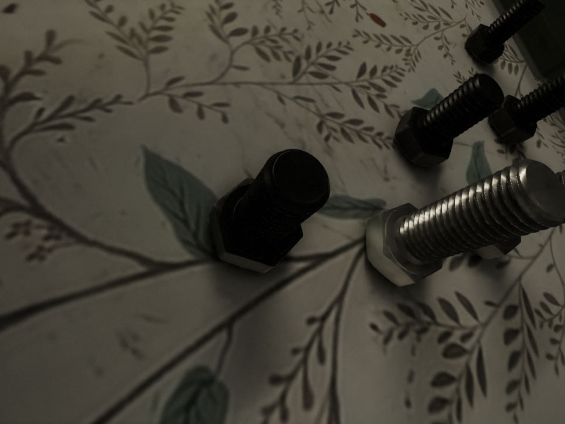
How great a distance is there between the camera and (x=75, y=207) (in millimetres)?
77

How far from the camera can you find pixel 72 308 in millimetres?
70

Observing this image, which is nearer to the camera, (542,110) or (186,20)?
(186,20)

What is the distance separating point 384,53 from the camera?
0.488 ft

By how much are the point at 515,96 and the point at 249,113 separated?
0.171 meters

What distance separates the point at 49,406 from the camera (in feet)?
0.206

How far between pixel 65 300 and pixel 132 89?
0.059 m

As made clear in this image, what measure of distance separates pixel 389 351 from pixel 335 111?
0.085m

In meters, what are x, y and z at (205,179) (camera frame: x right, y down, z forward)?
(-0.022, -0.009, 0.092)

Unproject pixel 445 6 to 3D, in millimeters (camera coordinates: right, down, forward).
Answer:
(98, -124, 192)

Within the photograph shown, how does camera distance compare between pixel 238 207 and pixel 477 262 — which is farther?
pixel 477 262

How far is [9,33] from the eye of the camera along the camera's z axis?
0.086 m

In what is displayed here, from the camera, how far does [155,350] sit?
0.238ft

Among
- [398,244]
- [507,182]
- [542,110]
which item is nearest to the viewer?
[507,182]

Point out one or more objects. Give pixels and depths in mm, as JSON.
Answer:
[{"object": "black screw", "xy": [251, 238], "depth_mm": 78}, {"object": "silver screw", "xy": [477, 206], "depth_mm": 73}]

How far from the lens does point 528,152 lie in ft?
0.548

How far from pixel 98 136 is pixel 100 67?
2.3 cm

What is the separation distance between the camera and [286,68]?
0.121 m
